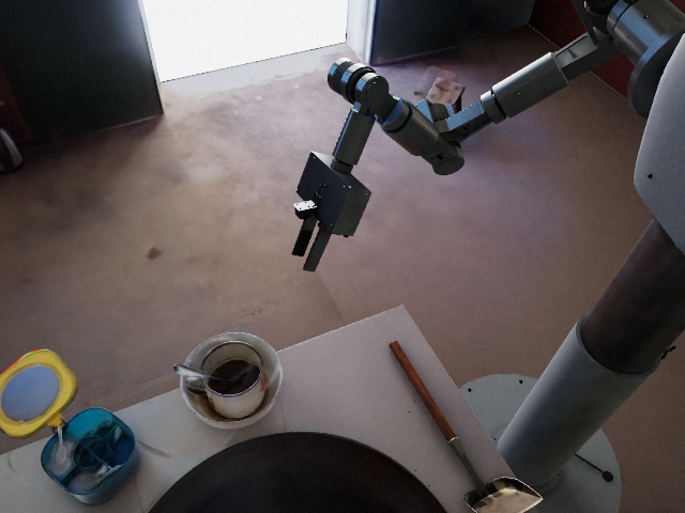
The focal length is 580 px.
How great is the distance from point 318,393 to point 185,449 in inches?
10.05

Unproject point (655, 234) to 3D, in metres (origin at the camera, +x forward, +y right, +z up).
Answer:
(0.865, 0.470, 0.033)

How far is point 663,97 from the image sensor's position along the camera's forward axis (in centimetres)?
78.0

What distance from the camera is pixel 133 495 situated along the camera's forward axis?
3.136ft

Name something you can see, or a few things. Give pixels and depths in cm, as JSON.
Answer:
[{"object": "spatula", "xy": [511, 488], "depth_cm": 97.7}, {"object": "seasoning box", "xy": [35, 406], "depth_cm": 92.7}, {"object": "white mug", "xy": [233, 366], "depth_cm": 106.4}]

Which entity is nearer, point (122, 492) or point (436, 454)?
point (122, 492)

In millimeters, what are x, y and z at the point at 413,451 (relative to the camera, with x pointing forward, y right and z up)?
(1029, 127, -349)

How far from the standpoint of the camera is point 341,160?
0.961 m

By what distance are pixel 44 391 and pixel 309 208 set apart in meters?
0.525

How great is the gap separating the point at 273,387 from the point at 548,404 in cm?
59.7

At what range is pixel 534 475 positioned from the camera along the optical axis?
1.434m

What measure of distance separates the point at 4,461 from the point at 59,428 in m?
0.129

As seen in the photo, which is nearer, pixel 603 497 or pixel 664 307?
pixel 664 307

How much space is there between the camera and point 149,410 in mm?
1051

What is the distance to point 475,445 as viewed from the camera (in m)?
1.042

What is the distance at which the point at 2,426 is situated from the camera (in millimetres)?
892

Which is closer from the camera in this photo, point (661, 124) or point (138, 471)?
point (661, 124)

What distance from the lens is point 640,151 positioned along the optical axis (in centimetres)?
84.5
